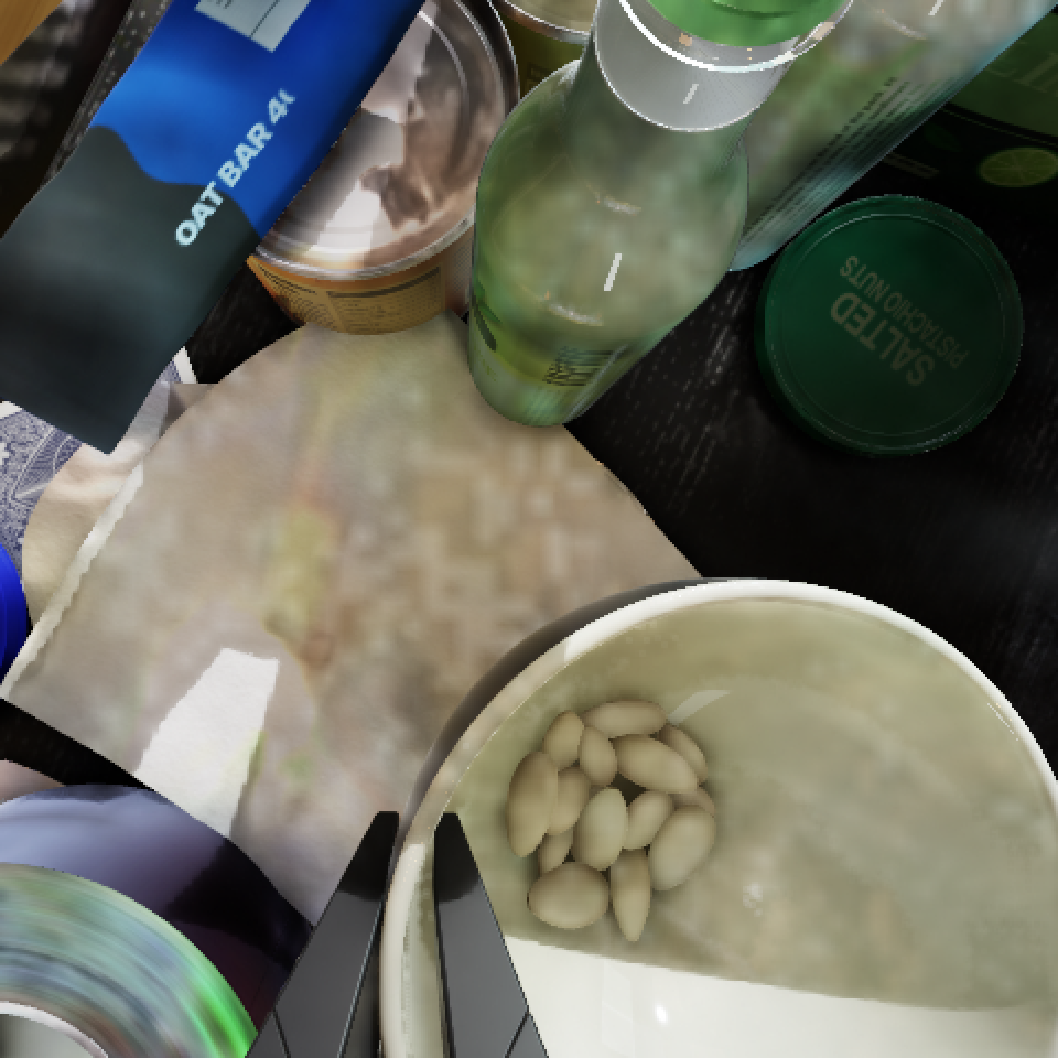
The distance between the camera and the green capped bottle near <651, 210> comes out to 0.08 m.
In reality, the green round lid near <869, 362> is 0.09 m wide.
Straight-line distance, the snack packet near <40, 296> to the green capped bottle near <651, 210>: 0.13 m.
Measured in 3D, the distance from the green round lid near <869, 362> to the seed near <567, 898> is 0.19 m.
The range from the camera to the seed near <567, 898> is 0.13 m.
The green round lid near <869, 362> appears at a camera distance of 0.19 m.
